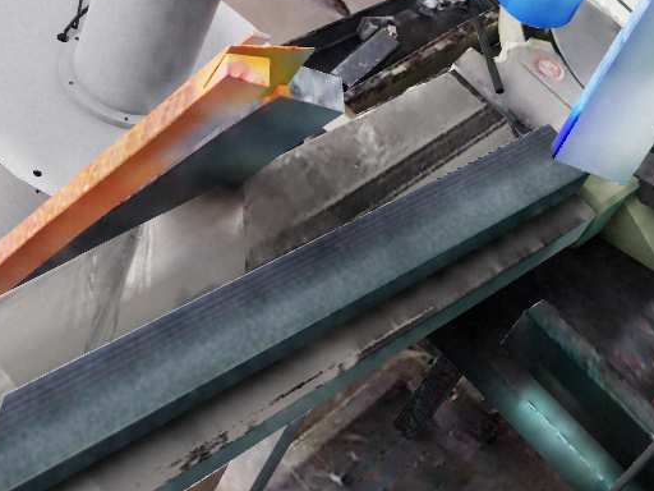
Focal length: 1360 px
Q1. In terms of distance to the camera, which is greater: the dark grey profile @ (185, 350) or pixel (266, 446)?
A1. pixel (266, 446)

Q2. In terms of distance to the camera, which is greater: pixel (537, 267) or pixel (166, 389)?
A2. pixel (537, 267)

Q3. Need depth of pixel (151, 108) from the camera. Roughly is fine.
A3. 182 centimeters

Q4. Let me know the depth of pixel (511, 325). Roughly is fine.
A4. 104 centimeters

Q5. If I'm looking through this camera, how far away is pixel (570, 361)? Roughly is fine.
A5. 98 centimeters

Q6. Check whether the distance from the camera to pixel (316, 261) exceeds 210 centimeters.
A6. no

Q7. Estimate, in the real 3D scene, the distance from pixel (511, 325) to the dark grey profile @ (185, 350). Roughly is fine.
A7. 33 centimeters

